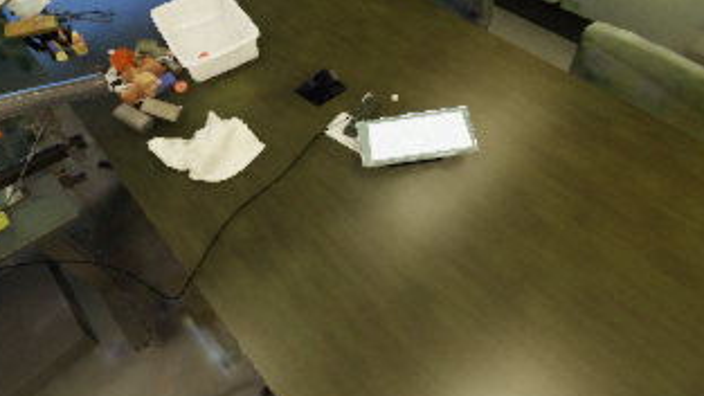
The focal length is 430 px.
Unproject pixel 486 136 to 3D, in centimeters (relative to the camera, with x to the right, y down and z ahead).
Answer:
(36.5, -18.3, 121.8)

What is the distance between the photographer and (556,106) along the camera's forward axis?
1268 millimetres

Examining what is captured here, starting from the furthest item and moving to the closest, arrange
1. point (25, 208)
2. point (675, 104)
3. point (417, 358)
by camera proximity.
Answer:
1. point (675, 104)
2. point (25, 208)
3. point (417, 358)

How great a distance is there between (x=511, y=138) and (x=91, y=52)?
1427 millimetres

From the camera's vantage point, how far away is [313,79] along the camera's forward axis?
4.402 feet

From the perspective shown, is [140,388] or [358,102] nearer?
[358,102]

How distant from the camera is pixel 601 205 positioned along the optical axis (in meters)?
1.103

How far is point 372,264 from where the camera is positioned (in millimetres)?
1031

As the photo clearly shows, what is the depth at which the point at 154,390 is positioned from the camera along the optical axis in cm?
158.3

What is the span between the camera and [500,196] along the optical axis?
111.9 centimetres

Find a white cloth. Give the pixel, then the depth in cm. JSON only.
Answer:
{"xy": [203, 154], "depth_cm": 110.3}

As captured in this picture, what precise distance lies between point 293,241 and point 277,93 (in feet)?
1.677

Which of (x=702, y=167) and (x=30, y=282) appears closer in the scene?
(x=702, y=167)

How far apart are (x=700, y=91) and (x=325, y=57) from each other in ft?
3.434

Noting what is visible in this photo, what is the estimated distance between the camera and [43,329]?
1451 mm

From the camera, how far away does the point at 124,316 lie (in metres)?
1.589

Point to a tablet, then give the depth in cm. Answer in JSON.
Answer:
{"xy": [430, 127], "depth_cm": 116.5}

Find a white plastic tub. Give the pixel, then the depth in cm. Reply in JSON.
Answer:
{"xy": [194, 21], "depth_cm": 149.1}

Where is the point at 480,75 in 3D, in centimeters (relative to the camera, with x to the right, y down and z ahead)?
(38.9, -39.2, 134.0)

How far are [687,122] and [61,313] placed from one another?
2033 mm
